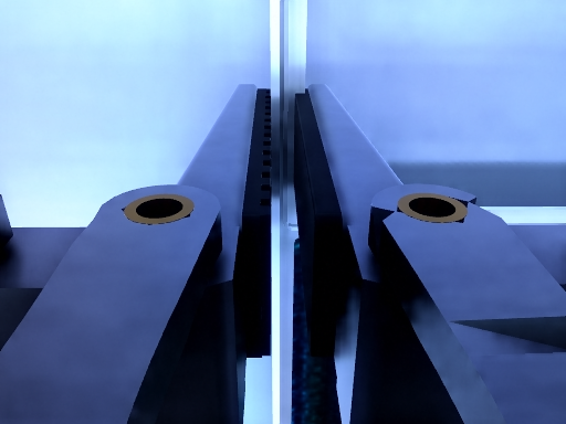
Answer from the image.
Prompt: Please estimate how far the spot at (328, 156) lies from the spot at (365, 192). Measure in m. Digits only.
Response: 0.014

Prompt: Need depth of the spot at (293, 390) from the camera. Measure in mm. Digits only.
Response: 139

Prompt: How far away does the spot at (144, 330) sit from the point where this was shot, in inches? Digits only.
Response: 1.2

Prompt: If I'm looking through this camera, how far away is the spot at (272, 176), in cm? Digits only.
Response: 10.8

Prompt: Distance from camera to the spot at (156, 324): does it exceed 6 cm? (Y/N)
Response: N.

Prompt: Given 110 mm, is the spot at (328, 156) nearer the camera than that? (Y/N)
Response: Y.

